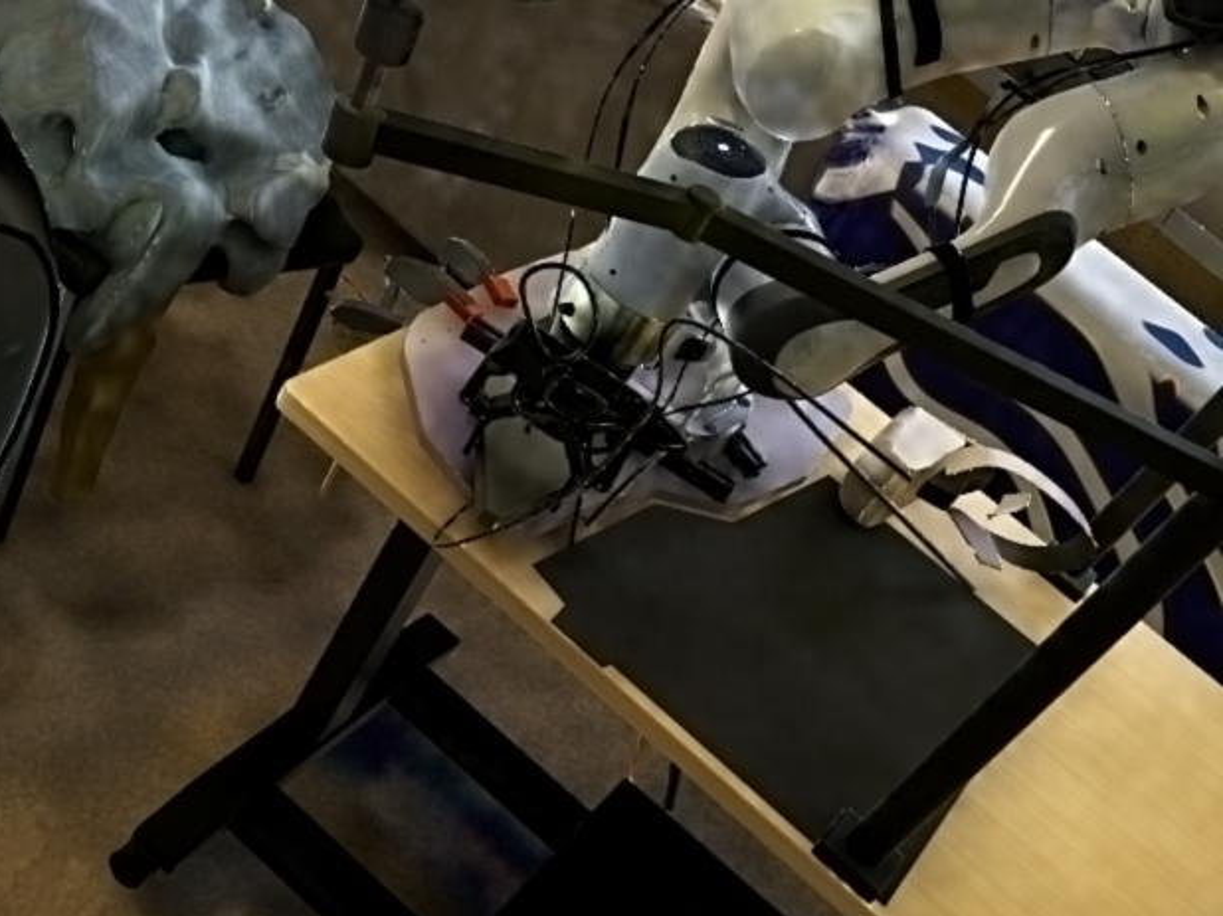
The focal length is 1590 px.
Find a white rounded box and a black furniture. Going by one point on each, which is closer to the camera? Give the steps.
White rounded box: at (903, 440), depth ~ 157.0 cm
Black furniture: at (317, 246), depth ~ 204.5 cm
Depths: 157.0 < 204.5
Closer: white rounded box
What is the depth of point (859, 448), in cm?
170.3
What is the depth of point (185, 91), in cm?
185.2
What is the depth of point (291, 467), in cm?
246.6
